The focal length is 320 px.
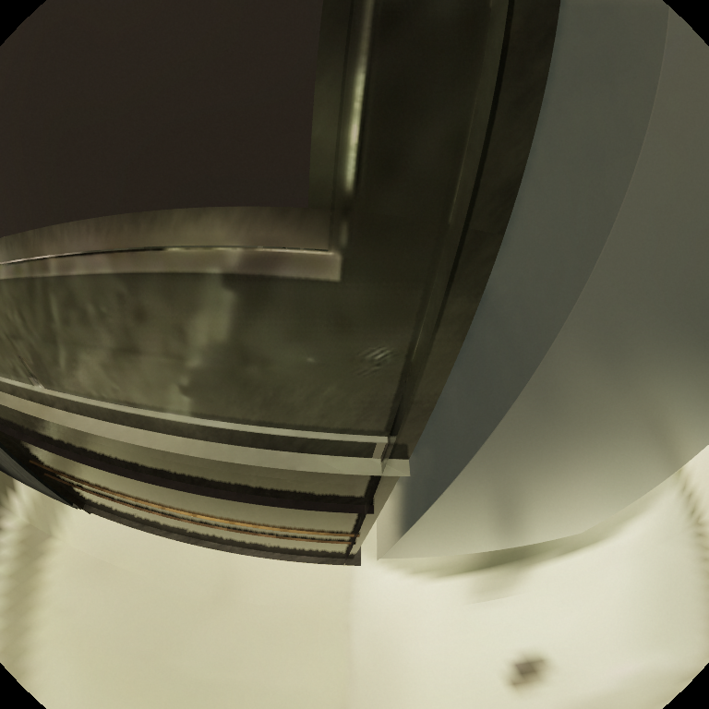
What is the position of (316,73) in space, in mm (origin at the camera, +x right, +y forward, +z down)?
(-22, 136, -162)

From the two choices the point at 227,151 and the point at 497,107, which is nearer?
the point at 497,107

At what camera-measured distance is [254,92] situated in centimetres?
14.2

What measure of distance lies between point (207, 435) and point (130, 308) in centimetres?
21.8

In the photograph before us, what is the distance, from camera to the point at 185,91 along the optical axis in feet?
0.444

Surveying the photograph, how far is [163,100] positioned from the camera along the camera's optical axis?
0.448 feet

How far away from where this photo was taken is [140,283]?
238 millimetres

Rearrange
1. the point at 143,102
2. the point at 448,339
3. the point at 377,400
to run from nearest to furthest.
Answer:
the point at 143,102, the point at 448,339, the point at 377,400

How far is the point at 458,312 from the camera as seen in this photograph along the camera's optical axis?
25.7 centimetres

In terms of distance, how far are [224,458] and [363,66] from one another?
1.478 ft

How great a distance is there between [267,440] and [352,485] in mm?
178

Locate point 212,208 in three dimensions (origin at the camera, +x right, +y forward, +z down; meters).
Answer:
(-0.099, 0.196, -0.102)

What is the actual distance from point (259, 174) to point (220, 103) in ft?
0.186

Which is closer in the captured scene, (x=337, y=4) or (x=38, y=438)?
(x=337, y=4)

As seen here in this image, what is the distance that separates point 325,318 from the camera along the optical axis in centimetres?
26.6

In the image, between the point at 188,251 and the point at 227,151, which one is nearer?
the point at 227,151

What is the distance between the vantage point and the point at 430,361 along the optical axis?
0.298m

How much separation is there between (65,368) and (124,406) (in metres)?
0.107

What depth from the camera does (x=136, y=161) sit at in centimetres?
16.4

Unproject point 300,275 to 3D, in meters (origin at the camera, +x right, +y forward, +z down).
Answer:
(-0.041, 0.237, -0.059)

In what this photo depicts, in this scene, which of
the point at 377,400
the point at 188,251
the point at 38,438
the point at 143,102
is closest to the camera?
the point at 143,102

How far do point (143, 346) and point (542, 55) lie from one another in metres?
0.419

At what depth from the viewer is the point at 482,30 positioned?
10.9 cm
